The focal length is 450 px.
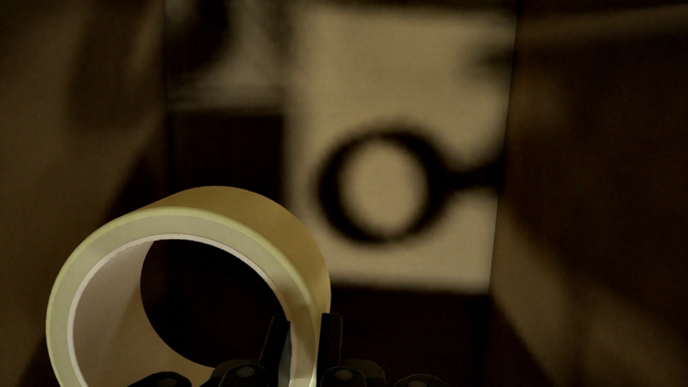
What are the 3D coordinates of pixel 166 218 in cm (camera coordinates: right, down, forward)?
(-5.9, 0.8, 14.7)

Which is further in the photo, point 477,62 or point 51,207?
point 477,62

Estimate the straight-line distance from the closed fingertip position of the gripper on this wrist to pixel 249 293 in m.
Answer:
0.241

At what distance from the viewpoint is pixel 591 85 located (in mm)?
240

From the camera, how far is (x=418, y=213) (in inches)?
14.83

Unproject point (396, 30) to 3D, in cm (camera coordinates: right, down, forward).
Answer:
(4.2, -12.8, 35.1)

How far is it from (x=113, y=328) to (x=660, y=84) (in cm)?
24.8

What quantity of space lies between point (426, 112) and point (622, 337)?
21.3 cm

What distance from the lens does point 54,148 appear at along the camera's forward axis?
22.8 cm

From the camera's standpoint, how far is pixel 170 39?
353 mm

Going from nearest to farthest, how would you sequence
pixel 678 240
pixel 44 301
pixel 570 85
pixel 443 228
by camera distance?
pixel 678 240 → pixel 44 301 → pixel 570 85 → pixel 443 228

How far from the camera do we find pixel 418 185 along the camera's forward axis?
372mm

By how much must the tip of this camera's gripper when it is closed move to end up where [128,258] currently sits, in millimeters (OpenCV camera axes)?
(-73, -27, 18)

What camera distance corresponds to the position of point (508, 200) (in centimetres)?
35.2

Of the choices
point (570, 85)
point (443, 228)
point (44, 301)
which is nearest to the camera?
point (44, 301)

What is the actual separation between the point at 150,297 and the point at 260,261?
24.3cm

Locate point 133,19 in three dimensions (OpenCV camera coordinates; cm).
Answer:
(-14.2, -11.7, 30.1)

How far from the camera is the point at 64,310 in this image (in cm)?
15.4

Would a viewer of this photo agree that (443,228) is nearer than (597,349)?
No

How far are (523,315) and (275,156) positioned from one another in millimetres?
224

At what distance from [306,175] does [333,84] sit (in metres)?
0.078

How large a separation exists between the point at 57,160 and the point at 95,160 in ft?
0.113

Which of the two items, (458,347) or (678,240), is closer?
(678,240)

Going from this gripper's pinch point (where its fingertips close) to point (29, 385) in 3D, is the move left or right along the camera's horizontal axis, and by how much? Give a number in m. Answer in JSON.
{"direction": "left", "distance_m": 0.140}

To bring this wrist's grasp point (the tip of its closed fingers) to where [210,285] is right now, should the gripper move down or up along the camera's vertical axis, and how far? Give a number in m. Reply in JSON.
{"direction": "down", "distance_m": 0.027}

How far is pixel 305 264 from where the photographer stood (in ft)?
0.531

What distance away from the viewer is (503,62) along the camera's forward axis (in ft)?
1.164
